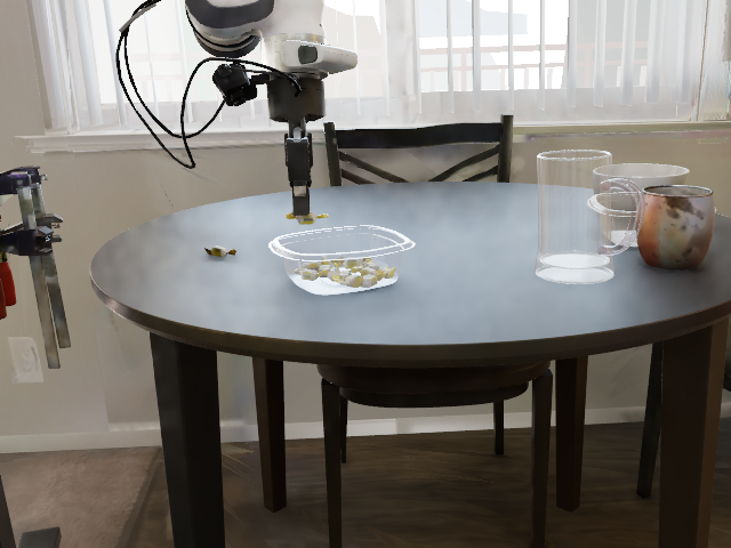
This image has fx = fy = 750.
Q: How far off is the clear lunchbox at x=359, y=271 from whoever took this picture, in centimetres? Answer in JSON.
A: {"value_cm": 92.2}
Q: Relative to the camera, is the black chair at x=353, y=385 farther off than the clear glass mug at x=573, y=202? Answer in JSON.
A: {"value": true}
Q: Does the camera see the spot at pixel x=617, y=430 from a shorter distance than the spot at pixel x=272, y=301? Answer in JSON.
A: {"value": false}
Q: Depth-wise, the copper mug at x=674, y=214 or the spot at pixel x=198, y=224: which comes first? Answer in JSON.
A: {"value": "copper mug at x=674, y=214"}
Q: how far the black chair at x=353, y=385 from the clear glass mug at x=573, y=202
I need it in centimetres. Answer in JSON.
A: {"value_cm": 69.2}
Q: Find out if the spot at pixel x=192, y=417 is farther than 60 cm from the camera
Answer in JSON.
A: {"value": true}
Q: For this image, is the spot at pixel x=154, y=343 less than 200 cm away from the camera? Answer in JSON.
A: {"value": true}
